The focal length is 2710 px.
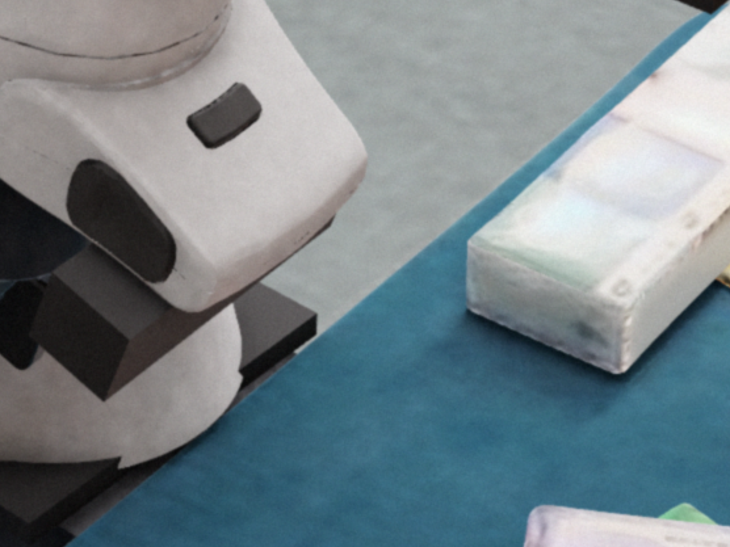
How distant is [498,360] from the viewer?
112.2 centimetres

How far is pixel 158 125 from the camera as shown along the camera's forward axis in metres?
0.625

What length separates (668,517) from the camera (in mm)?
991

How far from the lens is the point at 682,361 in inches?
44.31

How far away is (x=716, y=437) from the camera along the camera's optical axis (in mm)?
1088

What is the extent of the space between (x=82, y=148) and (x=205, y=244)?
0.036 meters

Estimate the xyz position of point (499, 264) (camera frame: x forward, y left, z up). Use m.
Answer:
(1.119, -0.055, 0.004)

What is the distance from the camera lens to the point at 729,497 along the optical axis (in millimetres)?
1060

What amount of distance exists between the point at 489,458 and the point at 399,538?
0.059m

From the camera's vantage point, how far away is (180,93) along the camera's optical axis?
0.632m

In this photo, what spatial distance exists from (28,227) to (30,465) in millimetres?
392

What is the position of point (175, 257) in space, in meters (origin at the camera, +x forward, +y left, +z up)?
(0.623, 0.044, 0.004)

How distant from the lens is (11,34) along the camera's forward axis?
606 mm

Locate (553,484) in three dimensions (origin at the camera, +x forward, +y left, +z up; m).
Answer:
(1.062, -0.074, -0.083)

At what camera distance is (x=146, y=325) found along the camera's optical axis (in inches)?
24.77
